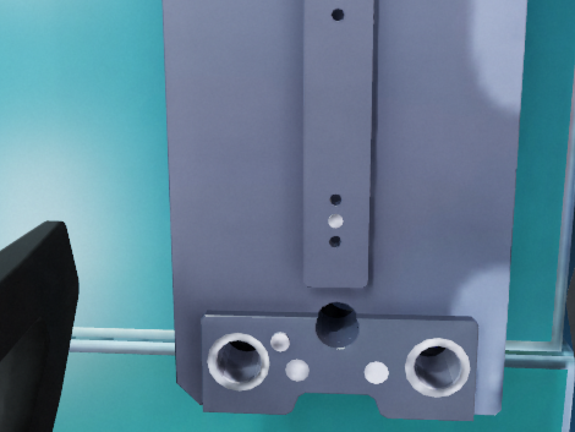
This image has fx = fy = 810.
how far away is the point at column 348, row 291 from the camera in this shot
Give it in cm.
Roughly 12.9 centimetres from the viewpoint.
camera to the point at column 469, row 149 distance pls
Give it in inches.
Somewhere near 4.8 inches.
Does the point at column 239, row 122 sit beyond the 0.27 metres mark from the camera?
No
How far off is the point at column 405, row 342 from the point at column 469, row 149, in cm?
Around 3.1 centimetres.
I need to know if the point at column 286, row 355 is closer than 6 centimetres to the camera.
No
